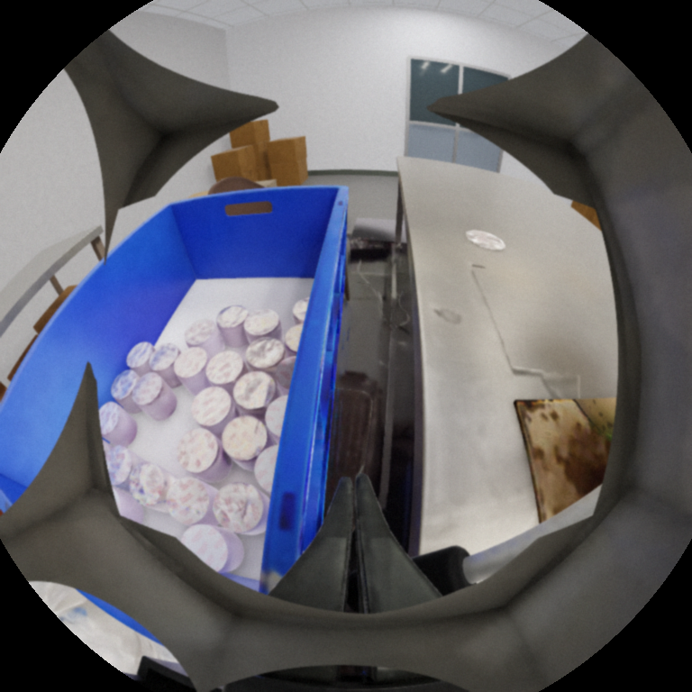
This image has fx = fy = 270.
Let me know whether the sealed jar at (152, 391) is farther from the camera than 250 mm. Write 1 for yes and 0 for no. 1
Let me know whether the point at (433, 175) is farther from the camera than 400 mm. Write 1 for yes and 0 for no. 1
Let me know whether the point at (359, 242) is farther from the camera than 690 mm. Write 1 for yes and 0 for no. 1
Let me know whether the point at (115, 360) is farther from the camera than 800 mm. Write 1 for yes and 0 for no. 0
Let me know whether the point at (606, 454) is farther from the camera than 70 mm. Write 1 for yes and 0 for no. 1
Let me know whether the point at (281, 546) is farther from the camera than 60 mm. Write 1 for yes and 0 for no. 1
